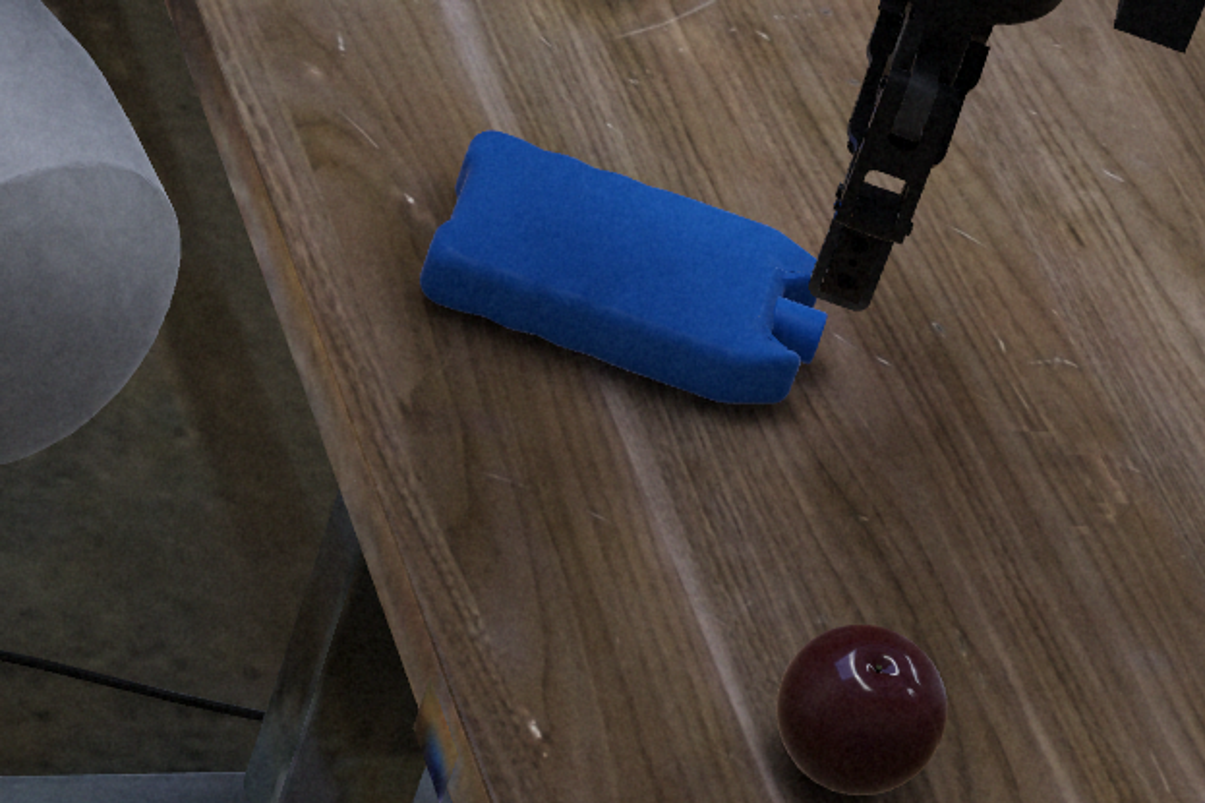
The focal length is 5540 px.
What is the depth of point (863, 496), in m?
1.921
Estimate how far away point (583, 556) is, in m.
1.850
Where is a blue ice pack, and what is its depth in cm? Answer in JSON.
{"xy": [639, 287], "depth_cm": 193.6}
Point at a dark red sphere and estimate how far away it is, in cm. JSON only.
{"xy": [875, 711], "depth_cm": 176.0}
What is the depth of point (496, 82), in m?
2.051
